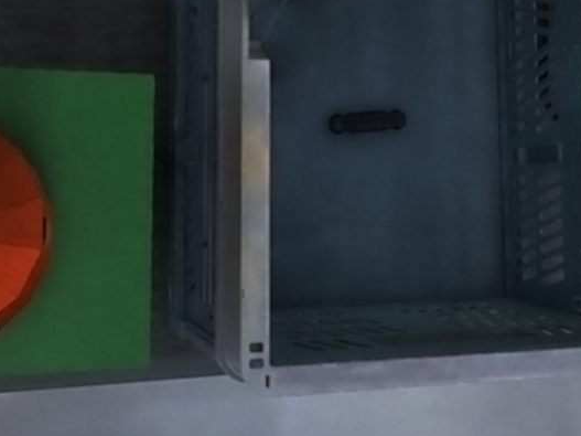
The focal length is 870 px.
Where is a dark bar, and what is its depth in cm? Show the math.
Pixel: (336, 126)
Endpoints: (328, 124), (406, 118)
Apparent size = √((406 - 328)² + (124 - 118)²) = 78 px
Real size ≈ 4.3 cm
Depth = focal length × real size / apparent size = 870 × 4.3 / 78 = 48.0 cm
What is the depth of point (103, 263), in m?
0.26
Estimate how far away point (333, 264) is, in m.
0.46
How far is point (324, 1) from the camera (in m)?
0.47
